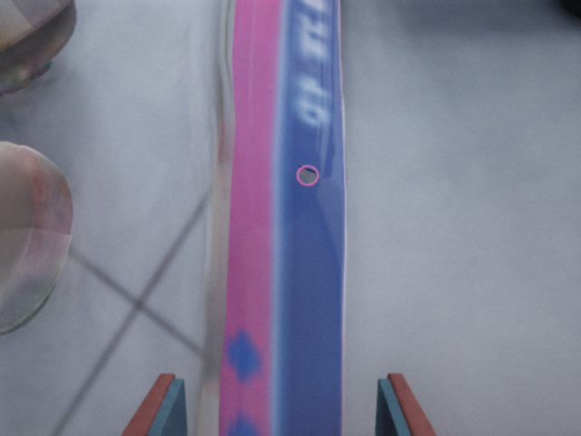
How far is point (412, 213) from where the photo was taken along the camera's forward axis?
164 millimetres

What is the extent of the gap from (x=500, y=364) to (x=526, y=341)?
1.4 cm

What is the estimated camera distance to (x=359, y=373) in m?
0.168

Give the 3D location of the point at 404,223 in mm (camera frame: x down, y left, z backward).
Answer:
(2, -48, -165)

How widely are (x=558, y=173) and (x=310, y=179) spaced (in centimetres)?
9.8

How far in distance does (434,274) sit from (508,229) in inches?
1.35

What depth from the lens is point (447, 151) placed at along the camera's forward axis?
0.162m

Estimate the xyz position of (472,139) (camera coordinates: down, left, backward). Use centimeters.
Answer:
(-3.2, -7.4, -16.0)

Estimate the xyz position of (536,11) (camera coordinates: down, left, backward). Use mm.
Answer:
(-82, -98, -156)

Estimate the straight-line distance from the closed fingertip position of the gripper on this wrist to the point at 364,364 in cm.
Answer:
5.9

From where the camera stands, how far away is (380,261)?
0.547 ft

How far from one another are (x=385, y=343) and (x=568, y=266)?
7.8 cm

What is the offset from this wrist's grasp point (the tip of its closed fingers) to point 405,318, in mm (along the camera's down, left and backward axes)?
(-12, -51, -45)

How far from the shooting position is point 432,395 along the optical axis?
6.44 inches

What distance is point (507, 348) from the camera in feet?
0.520

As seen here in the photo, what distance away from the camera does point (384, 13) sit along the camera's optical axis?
16.6 centimetres

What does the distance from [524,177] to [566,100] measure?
0.034m

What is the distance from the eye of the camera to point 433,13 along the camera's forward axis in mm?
162

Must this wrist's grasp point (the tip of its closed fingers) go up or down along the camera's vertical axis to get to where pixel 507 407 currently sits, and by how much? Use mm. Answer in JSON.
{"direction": "down", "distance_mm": 22}

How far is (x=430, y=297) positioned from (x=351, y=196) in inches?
2.10

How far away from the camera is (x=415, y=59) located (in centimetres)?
16.4

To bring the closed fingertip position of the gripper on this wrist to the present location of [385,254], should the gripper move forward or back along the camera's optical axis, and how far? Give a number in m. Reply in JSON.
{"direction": "forward", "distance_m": 0.046}
